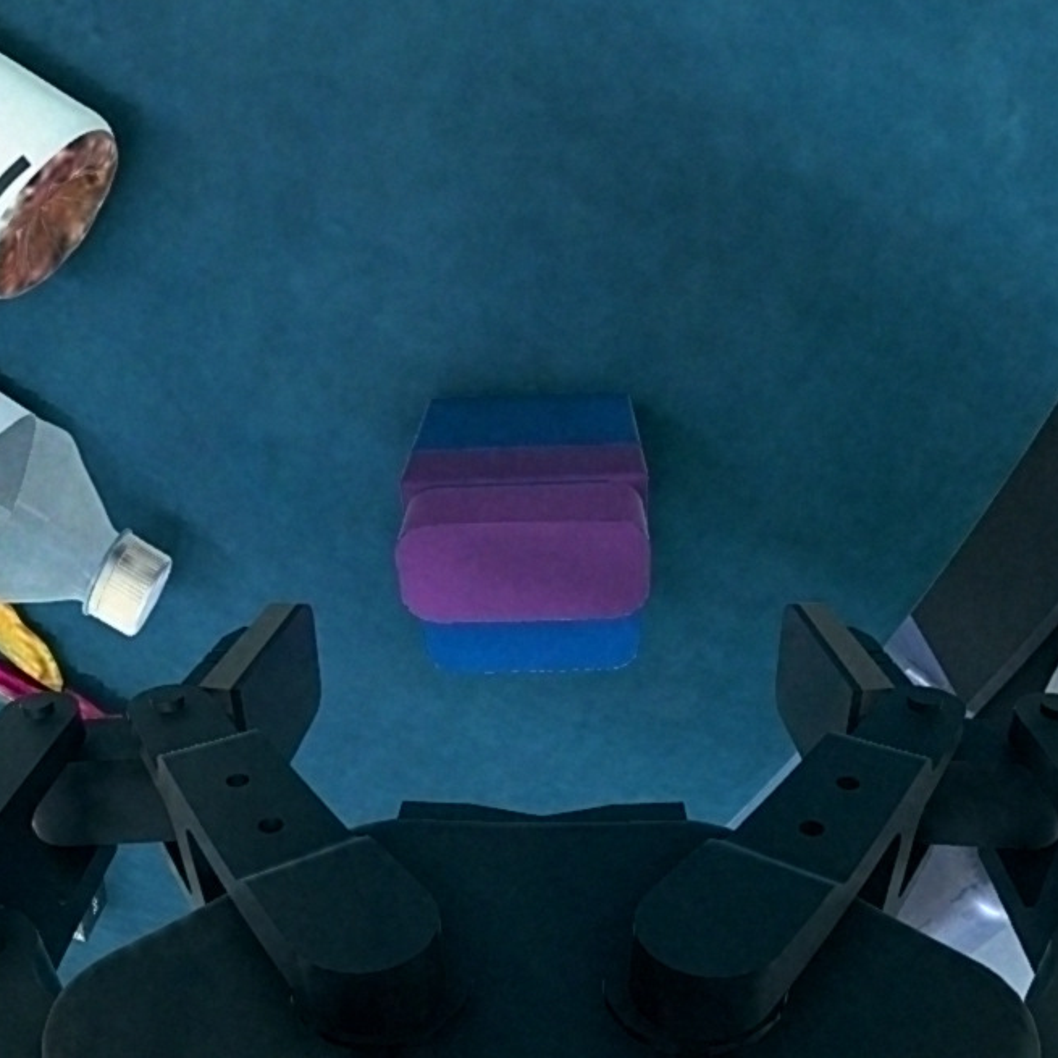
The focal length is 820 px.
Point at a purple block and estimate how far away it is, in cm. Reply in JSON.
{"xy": [574, 577], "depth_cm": 19.8}
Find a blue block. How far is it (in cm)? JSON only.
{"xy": [459, 415], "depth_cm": 24.8}
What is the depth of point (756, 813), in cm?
7.0
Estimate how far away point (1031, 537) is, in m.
0.34
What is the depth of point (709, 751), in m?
0.33
